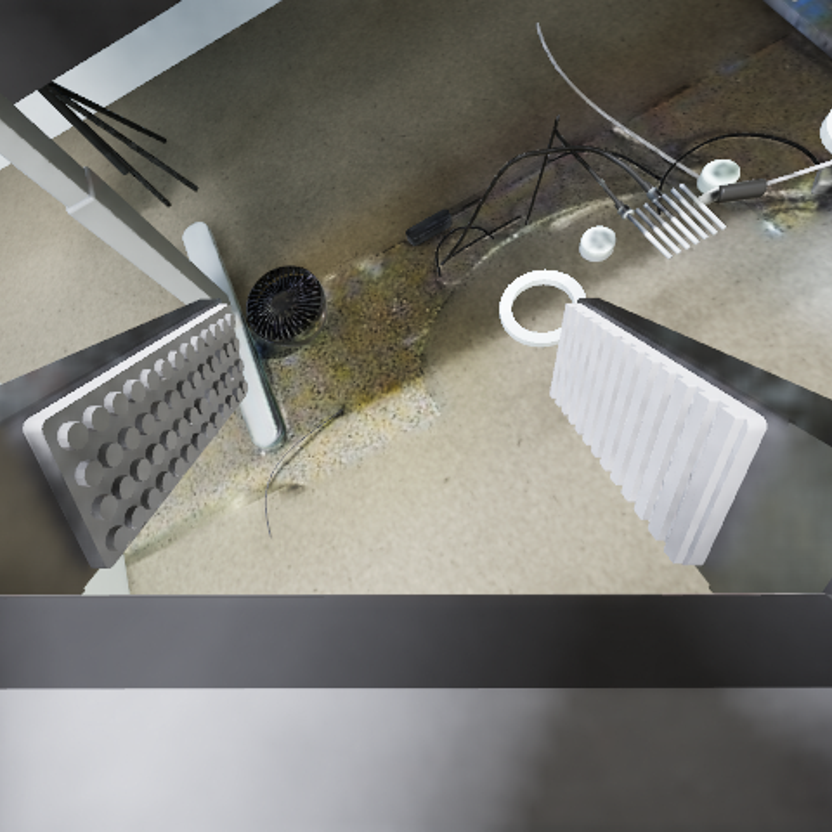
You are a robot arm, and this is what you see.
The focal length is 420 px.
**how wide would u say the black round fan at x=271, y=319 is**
17.9 cm.

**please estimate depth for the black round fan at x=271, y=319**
88.2 cm.

